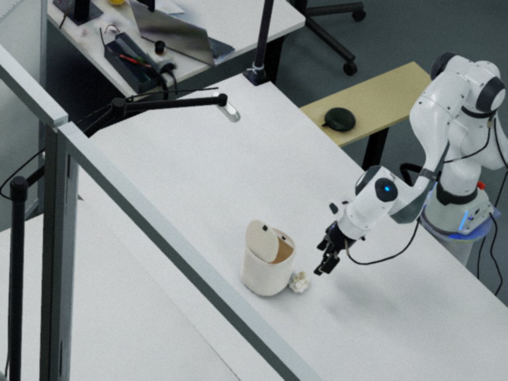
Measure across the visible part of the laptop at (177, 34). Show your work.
Actual size ≈ 33.4 cm
Edge pixels: (134, 17), (229, 56)
Size in pixels = √((229 − 134)² + (56 − 17)²) = 103 px
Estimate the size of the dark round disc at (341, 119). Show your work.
Actual size ≈ 10.0 cm
Edge pixels: (325, 114), (355, 124)
Size in pixels = √((355 − 325)² + (124 − 114)²) = 32 px
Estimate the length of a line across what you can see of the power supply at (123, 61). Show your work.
Actual size ≈ 8.2 cm
Edge pixels: (115, 69), (134, 52)
Size in pixels = √((134 − 115)² + (69 − 52)²) = 25 px
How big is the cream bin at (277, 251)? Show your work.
Actual size ≈ 18.7 cm
Edge pixels: (258, 294), (274, 228)
Size in pixels = √((274 − 258)² + (294 − 228)²) = 68 px
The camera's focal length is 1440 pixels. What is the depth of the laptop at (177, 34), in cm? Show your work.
Distance = focal length × actual size ÷ size in pixels = 1440 × 33.4 ÷ 103 = 467.0 cm
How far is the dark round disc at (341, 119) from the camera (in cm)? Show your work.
Distance = focal length × actual size ÷ size in pixels = 1440 × 10.0 ÷ 32 = 450.0 cm
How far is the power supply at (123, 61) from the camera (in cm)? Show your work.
Distance = focal length × actual size ÷ size in pixels = 1440 × 8.2 ÷ 25 = 472.3 cm
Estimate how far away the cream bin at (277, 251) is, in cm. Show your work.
Distance = focal length × actual size ÷ size in pixels = 1440 × 18.7 ÷ 68 = 396.0 cm
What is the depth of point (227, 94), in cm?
455.5
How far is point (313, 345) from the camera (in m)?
3.879
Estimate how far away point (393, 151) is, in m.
5.595
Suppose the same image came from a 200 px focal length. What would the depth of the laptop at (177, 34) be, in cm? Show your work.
Distance = focal length × actual size ÷ size in pixels = 200 × 33.4 ÷ 103 = 64.9 cm
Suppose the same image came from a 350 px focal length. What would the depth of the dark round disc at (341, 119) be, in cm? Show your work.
Distance = focal length × actual size ÷ size in pixels = 350 × 10.0 ÷ 32 = 109.4 cm
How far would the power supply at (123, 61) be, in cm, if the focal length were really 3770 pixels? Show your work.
Distance = focal length × actual size ÷ size in pixels = 3770 × 8.2 ÷ 25 = 1236.6 cm
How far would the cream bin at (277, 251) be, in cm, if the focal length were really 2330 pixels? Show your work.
Distance = focal length × actual size ÷ size in pixels = 2330 × 18.7 ÷ 68 = 640.8 cm
